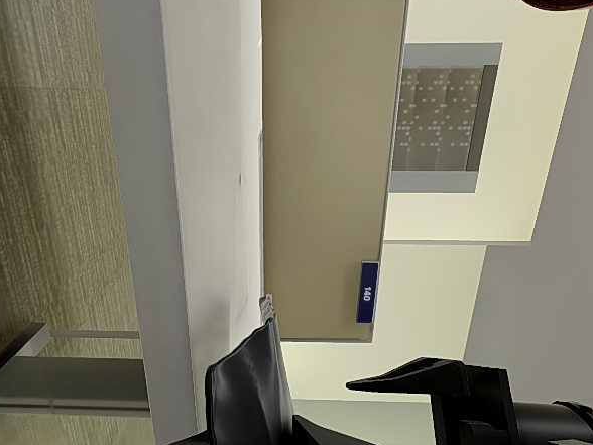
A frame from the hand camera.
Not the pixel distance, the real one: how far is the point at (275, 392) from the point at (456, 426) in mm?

196 millimeters.

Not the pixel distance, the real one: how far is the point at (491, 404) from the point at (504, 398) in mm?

16 millimeters.

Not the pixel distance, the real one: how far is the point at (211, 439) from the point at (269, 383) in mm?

35 millimeters.

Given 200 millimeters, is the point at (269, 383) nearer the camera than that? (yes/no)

Yes.

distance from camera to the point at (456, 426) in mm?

279 millimeters.

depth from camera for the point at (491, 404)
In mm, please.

258 millimeters.

